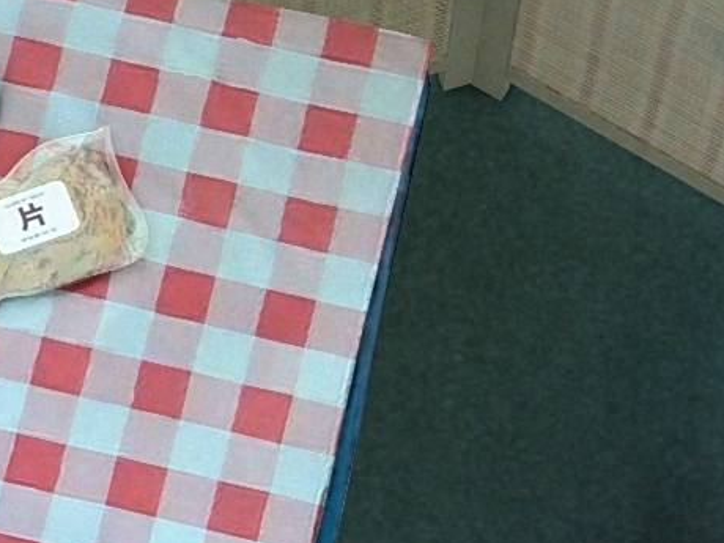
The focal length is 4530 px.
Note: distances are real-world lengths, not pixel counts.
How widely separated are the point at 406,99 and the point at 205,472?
0.345m

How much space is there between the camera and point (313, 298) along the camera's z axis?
349.9 cm

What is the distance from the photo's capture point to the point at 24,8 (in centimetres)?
356.5

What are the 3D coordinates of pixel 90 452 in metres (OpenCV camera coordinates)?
(-0.206, 0.138, 3.447)

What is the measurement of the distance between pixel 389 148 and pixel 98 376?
0.966 ft

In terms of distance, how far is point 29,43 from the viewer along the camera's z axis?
355.6 cm

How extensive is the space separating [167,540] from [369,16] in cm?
86.8

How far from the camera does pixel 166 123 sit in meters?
3.539

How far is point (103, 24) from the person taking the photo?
356.4 centimetres

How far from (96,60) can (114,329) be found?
0.223 m

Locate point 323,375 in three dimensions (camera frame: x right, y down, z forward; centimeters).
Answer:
(-3.0, 8.0, 347.8)

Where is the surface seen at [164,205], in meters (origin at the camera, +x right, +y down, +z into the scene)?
(-0.153, -0.051, 3.516)

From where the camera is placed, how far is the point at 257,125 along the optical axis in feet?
11.621

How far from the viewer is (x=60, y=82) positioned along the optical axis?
354.6cm

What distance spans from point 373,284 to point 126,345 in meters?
0.197

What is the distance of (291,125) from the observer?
3.544 meters

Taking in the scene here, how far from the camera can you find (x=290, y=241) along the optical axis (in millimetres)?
3513
